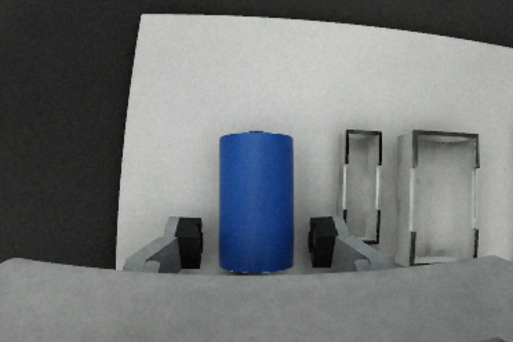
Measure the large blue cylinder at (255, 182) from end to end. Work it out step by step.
Physical size ≈ 5.8 cm
Edges: (255, 131), (255, 273)
Size in pixels = 273 − 131 = 142 px
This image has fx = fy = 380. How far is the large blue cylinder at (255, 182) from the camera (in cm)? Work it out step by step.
Depth = focal length × physical size / size in pixels = 380 × 5.8 / 142 = 15.5 cm
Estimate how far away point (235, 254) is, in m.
0.149
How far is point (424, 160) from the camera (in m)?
0.186
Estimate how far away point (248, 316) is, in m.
0.100
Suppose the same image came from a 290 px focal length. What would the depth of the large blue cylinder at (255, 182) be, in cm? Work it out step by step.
Depth = focal length × physical size / size in pixels = 290 × 5.8 / 142 = 11.8 cm
